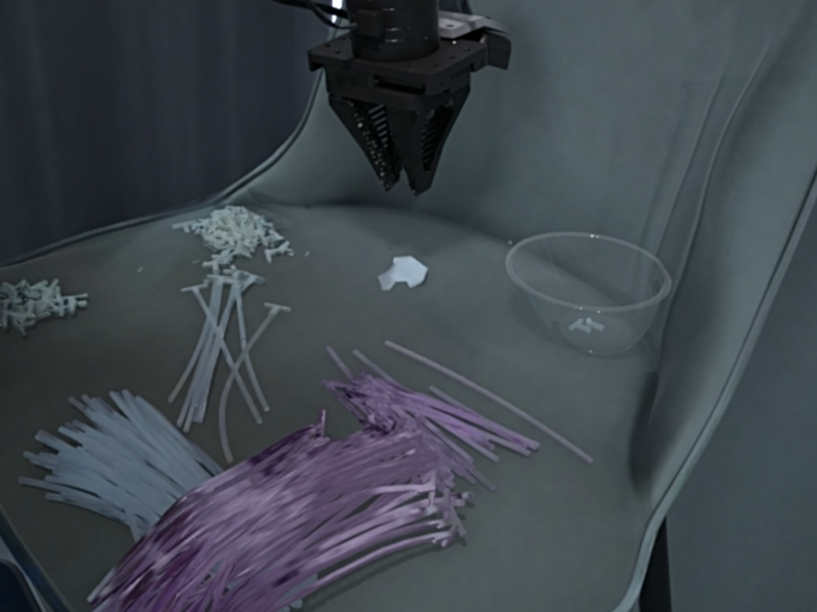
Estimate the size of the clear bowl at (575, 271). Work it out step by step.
Physical size ≈ 10.5 cm
Opposite edges: (512, 247), (651, 322)
Size in pixels = √((651 − 512)² + (322 − 247)²) = 158 px
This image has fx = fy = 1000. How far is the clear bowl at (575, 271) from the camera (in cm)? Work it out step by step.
Depth = focal length × physical size / size in pixels = 1000 × 10.5 / 158 = 66.5 cm
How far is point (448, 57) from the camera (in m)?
0.62
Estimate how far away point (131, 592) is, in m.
0.44
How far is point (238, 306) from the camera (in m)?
0.67
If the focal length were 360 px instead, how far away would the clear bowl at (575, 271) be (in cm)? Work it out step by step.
Depth = focal length × physical size / size in pixels = 360 × 10.5 / 158 = 23.9 cm
